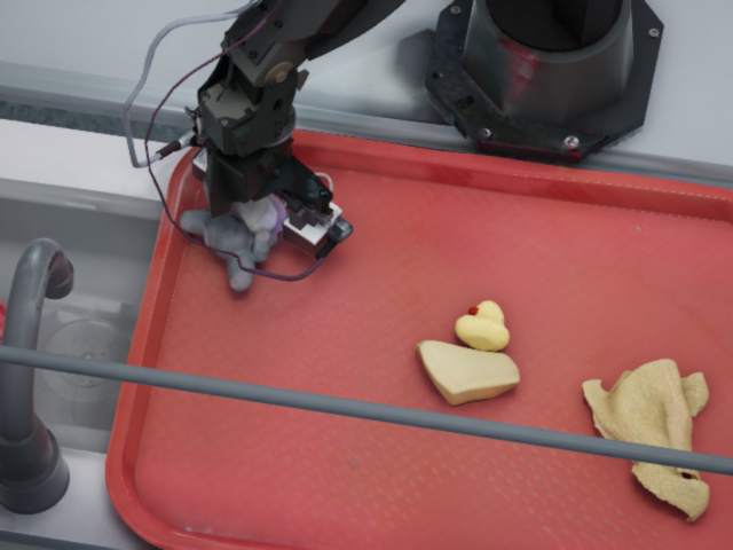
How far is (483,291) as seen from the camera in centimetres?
141.6

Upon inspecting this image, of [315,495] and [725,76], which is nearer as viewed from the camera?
[315,495]

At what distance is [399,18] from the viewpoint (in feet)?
4.971

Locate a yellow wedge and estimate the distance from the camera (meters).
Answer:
[479, 367], 1.360 meters

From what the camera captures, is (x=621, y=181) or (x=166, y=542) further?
(x=621, y=181)

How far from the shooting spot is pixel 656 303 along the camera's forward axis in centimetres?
141.3

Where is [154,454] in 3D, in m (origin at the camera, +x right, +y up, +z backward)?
(-0.129, -0.109, -1.356)

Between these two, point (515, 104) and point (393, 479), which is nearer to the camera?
point (393, 479)

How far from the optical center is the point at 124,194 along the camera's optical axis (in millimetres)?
1457

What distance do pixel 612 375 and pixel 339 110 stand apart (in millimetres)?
258

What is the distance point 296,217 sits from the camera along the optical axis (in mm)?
1367

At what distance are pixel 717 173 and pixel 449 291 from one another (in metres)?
0.195

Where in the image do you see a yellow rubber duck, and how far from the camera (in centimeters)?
(485,327), 137.4 centimeters

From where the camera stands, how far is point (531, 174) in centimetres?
144.3

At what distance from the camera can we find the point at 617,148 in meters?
1.464

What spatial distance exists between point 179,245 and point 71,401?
0.414 ft

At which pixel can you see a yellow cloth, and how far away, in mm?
[640, 401], 1347 mm

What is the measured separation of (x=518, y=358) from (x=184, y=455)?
21.7 cm

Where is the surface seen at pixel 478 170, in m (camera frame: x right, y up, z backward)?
(0.072, 0.068, -1.445)

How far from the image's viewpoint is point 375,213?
1444mm
